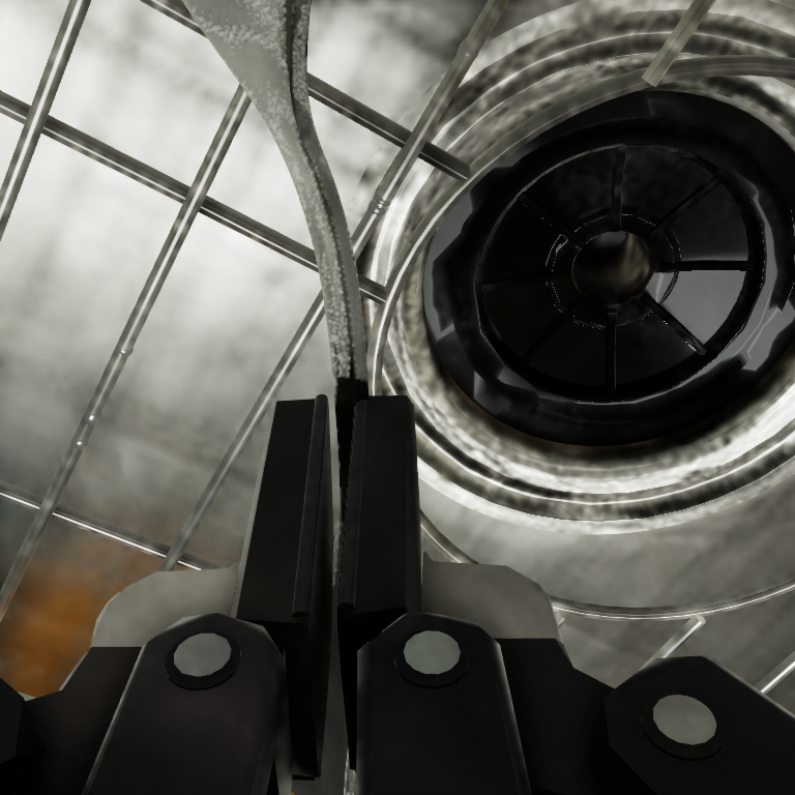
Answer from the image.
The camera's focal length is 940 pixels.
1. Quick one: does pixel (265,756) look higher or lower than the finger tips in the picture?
lower
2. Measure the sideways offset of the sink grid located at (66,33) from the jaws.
0.043 m left
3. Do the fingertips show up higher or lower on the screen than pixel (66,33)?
lower
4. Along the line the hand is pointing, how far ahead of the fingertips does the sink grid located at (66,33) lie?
approximately 0.052 m
